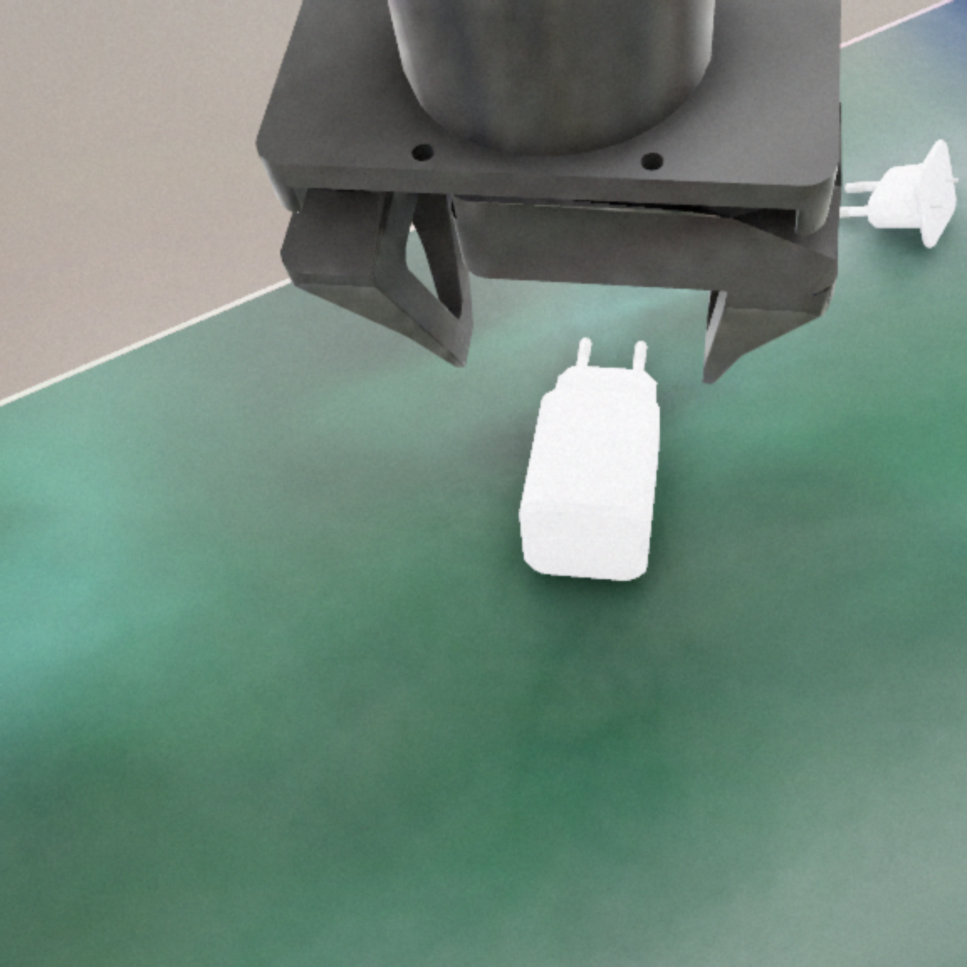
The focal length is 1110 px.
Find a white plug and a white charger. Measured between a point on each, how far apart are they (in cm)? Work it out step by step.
White plug: pixel (927, 182), depth ~ 42.4 cm
White charger: pixel (601, 413), depth ~ 33.9 cm
Difference across the image ~ 15.9 cm
Depth difference = 42.4 - 33.9 = 8.5 cm
Total distance = sqrt(difference across the image**2 + depth difference**2) = sqrt(15.9**2 + 8.5**2) = 18.0 cm
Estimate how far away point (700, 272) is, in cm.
20.7
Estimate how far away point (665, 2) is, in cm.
17.2
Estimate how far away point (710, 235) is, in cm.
20.1
